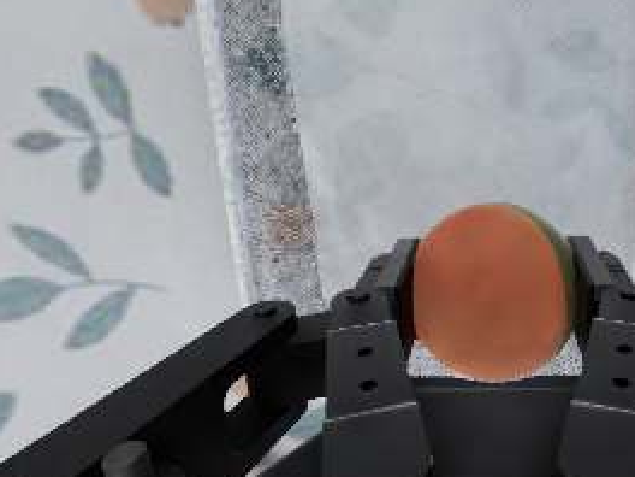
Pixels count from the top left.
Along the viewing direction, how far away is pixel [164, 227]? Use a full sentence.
The distance from the camera to pixel [164, 227] comes out to 25.0 centimetres.

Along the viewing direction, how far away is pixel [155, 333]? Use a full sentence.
Looking through the camera, pixel [155, 333] is about 27.2 centimetres away.

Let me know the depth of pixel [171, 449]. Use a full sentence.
The distance from the camera to pixel [171, 449] comes out to 9.4 centimetres.

